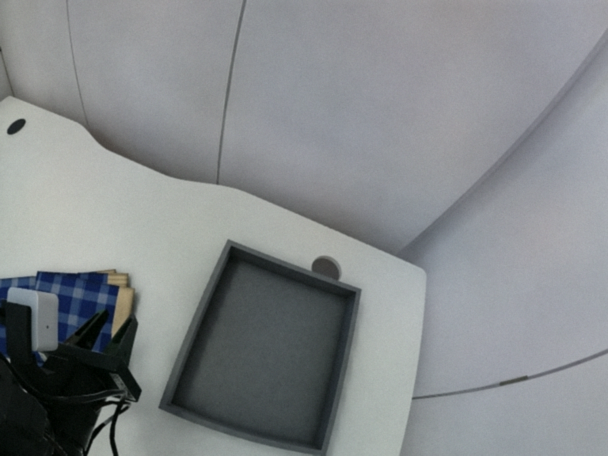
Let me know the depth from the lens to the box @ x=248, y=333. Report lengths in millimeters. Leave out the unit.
365

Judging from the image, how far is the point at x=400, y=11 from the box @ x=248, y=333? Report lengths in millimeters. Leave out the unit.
441

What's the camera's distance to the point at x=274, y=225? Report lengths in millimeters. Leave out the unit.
474

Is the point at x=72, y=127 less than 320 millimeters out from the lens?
No

